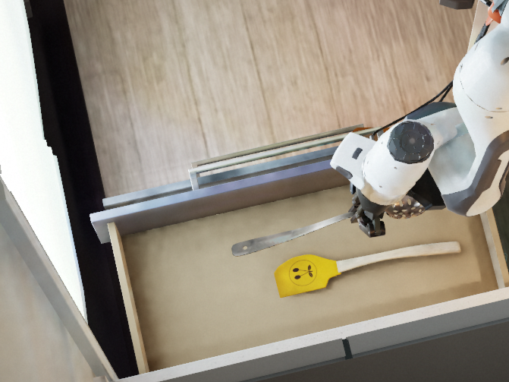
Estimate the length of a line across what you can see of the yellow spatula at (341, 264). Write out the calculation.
Real size ≈ 29.1 cm
Edge pixels: (275, 280), (442, 242)
Size in the image = √((442 − 275)² + (280 − 242)²) = 171 px
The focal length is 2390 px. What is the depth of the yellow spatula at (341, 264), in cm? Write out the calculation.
Distance = focal length × real size ÷ size in the image = 2390 × 29.1 ÷ 171 = 406.7 cm
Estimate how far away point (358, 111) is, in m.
4.898
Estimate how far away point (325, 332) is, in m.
3.863
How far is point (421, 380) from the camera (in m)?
2.251
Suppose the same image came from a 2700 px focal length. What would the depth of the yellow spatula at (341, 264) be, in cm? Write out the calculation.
Distance = focal length × real size ÷ size in the image = 2700 × 29.1 ÷ 171 = 459.5 cm
